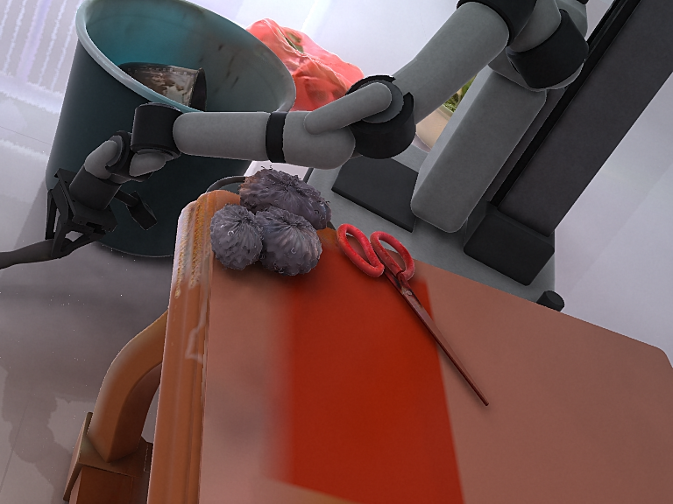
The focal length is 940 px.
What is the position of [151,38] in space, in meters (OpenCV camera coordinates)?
(-0.308, -0.356, 1.571)

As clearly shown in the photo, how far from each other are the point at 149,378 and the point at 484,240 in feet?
2.247

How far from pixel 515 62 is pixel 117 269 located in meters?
0.675

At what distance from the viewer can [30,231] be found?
1444mm

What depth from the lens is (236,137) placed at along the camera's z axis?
45.71 inches

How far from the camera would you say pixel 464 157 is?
146.7 cm

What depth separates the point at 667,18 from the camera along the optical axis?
52.58 inches

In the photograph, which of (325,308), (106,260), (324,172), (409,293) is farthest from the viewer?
(324,172)

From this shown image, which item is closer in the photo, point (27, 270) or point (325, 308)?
point (325, 308)

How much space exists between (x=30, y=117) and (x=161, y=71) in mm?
338

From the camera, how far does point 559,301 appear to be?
152.1cm

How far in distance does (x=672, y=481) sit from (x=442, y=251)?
689 millimetres

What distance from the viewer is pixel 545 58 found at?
4.078ft

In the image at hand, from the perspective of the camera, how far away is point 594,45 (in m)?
1.397

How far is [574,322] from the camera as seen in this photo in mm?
1047

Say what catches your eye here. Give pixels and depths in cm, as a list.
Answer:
- red scissors [375, 270]: 93.2 cm

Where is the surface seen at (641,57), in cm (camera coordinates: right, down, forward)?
(44.2, -28.3, 137.0)

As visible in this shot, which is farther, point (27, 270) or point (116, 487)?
point (27, 270)
